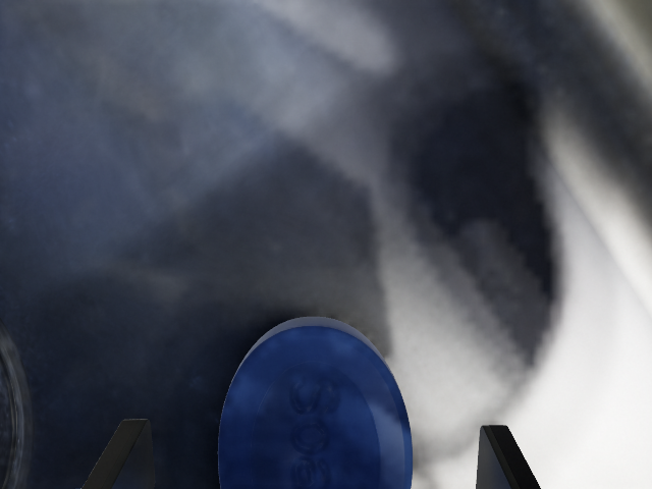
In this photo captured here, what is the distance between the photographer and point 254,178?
217 mm

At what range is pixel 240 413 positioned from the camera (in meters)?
0.187

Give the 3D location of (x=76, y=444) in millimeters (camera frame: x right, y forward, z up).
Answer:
(-80, 218, -64)

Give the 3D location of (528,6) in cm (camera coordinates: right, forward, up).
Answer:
(6.2, 21.0, 7.4)

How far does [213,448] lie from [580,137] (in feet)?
0.503

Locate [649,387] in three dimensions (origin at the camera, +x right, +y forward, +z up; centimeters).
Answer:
(10.4, 21.7, -4.6)

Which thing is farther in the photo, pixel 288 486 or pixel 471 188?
pixel 471 188

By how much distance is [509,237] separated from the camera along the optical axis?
0.713 ft

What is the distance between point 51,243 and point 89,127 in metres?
0.039

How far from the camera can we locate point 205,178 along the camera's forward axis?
0.217m

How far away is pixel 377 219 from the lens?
21.7 centimetres

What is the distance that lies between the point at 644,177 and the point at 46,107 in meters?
0.189

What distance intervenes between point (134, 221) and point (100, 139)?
29mm

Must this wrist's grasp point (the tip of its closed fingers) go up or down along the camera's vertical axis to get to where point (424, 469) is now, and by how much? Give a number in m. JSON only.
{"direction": "down", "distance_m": 0.020}

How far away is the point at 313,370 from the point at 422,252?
56mm

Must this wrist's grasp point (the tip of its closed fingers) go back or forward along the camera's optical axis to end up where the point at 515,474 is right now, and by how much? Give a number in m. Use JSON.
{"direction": "back", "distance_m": 0.041}

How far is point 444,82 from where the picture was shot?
0.217m

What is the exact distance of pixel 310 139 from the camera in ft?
0.713

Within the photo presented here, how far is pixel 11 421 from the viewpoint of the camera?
0.221 metres

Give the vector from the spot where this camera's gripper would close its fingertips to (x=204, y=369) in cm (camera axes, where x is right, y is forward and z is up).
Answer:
(-3.6, 2.5, 1.2)

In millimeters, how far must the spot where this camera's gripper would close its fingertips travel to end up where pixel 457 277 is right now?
66

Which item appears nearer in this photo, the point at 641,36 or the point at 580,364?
the point at 641,36

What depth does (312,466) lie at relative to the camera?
19.2cm

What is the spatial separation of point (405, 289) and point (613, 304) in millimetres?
67

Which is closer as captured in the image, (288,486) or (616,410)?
(288,486)
